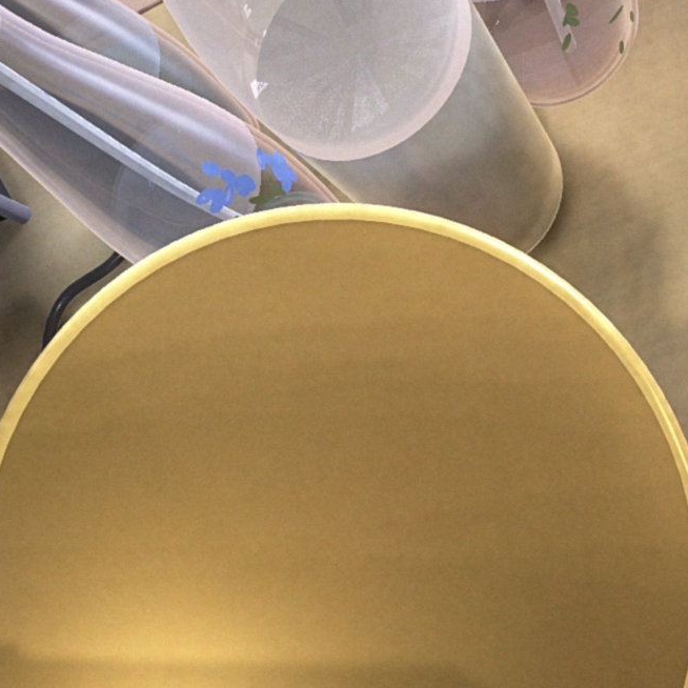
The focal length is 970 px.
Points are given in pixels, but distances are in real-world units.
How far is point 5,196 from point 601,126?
0.32 m

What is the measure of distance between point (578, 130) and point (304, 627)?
0.33 m

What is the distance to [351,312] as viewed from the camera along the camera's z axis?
11.7 cm

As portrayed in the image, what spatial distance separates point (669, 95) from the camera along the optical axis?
384 millimetres

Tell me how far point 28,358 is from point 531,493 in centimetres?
42.4

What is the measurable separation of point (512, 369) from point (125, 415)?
0.153ft

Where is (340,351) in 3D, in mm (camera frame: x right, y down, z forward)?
(0, 1, 116)

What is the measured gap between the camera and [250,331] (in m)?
0.12

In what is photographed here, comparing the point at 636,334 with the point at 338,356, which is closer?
the point at 338,356

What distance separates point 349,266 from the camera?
4.66 inches

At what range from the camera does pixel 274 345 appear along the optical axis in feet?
0.38

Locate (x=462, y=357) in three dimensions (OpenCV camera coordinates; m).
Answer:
(0.014, 0.002, 0.116)

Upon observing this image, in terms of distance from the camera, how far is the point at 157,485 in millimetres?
113

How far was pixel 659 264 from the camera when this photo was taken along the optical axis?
14.59 inches

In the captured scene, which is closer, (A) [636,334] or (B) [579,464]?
(B) [579,464]

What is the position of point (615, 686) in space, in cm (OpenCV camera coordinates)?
(3.1, 3.9, 10.9)

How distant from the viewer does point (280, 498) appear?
0.11 metres

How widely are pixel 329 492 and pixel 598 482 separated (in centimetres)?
3.1

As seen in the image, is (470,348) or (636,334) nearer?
(470,348)

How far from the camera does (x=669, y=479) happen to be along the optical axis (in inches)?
4.48
